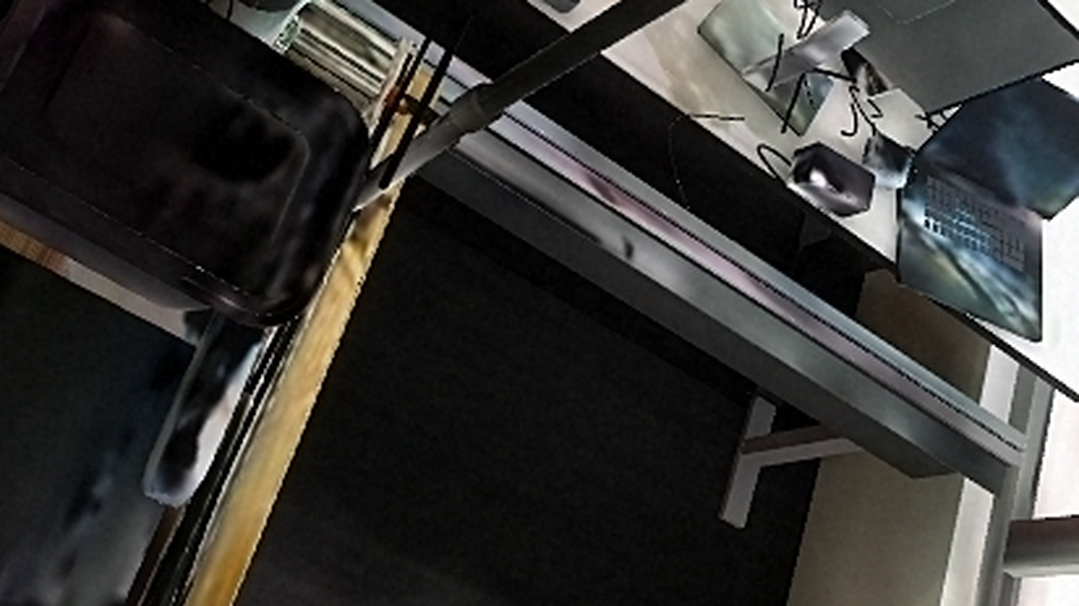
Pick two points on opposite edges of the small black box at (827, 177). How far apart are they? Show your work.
Actual span: about 14.1 cm
Opposite edges: (792, 157), (870, 203)
Span in pixels = sqrt((870 - 792)^2 + (203 - 157)^2) = 91 px
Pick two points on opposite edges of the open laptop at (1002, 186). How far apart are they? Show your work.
Actual span: about 38.9 cm
Opposite edges: (942, 302), (1056, 86)
Span in pixels = sqrt((1056 - 942)^2 + (302 - 86)^2) = 244 px
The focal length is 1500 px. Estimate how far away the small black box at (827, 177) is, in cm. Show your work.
Depth = focal length * actual span / span in pixels = 1500 * 14.1 / 91 = 232.4 cm
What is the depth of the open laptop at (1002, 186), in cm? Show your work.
Depth = focal length * actual span / span in pixels = 1500 * 38.9 / 244 = 239.1 cm
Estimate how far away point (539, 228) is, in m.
2.466
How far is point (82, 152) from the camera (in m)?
1.476
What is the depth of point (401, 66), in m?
1.935
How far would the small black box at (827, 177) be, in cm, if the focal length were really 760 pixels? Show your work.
Depth = focal length * actual span / span in pixels = 760 * 14.1 / 91 = 117.8 cm
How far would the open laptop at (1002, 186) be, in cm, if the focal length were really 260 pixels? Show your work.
Depth = focal length * actual span / span in pixels = 260 * 38.9 / 244 = 41.5 cm
